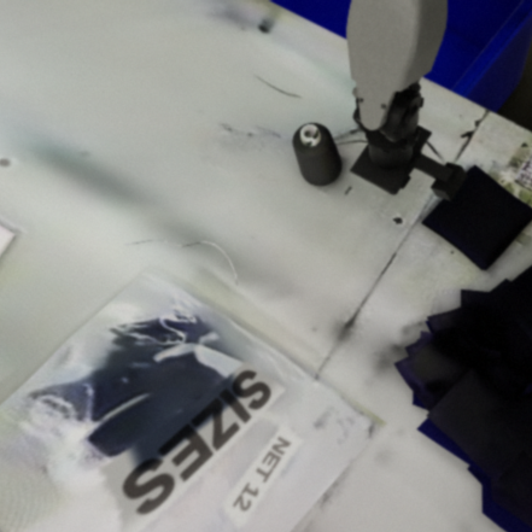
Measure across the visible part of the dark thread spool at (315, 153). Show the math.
Physical size ≈ 5.8 cm
Endpoints: (296, 160), (336, 147)
Size in the image = √((336 - 296)² + (160 - 147)²) = 42 px
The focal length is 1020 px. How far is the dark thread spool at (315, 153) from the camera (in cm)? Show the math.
Distance = focal length × physical size / size in the image = 1020 × 5.8 / 42 = 140.9 cm
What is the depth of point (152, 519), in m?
1.353
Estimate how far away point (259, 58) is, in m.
1.570
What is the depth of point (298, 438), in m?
1.371
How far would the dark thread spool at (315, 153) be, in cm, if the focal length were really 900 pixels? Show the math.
Distance = focal length × physical size / size in the image = 900 × 5.8 / 42 = 124.3 cm
